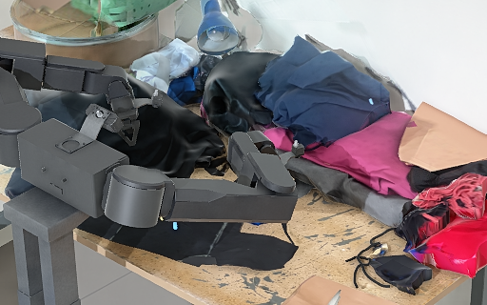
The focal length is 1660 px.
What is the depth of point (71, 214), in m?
3.763
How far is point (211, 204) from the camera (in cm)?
376.0
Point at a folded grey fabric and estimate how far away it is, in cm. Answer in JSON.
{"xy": [399, 205], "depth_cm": 421.6}
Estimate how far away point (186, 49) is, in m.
4.812
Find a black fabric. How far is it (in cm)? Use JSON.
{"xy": [239, 95], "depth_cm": 452.4}
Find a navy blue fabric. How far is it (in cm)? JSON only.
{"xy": [330, 108], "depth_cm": 440.1}
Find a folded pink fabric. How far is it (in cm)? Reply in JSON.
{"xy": [366, 150], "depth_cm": 433.4}
